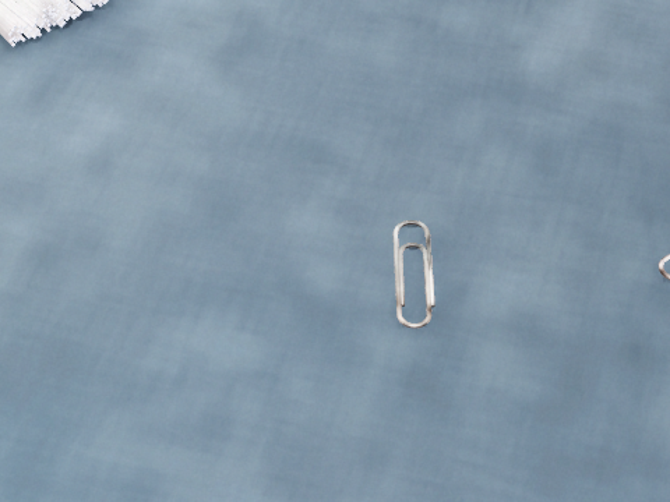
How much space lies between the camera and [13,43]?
33.9 cm

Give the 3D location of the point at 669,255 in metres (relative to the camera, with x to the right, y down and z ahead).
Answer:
(0.069, 0.001, 0.297)

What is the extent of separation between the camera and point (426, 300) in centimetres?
29.0

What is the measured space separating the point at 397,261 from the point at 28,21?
109 millimetres

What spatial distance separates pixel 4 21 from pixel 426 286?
0.121 m

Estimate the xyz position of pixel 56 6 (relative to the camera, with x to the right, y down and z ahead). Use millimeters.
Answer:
(-66, -58, 345)

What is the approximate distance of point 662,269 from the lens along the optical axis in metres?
0.294

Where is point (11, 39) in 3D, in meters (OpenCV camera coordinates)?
(-0.075, -0.049, 0.338)

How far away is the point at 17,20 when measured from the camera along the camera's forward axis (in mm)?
340

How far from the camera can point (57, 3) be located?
0.341 metres

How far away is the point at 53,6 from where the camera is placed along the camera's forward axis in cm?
34.3

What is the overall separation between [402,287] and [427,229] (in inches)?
0.65

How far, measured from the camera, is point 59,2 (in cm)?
34.3

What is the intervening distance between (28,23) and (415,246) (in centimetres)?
11.0

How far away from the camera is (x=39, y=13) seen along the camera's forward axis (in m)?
0.339

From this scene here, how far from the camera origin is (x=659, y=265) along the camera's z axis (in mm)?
295
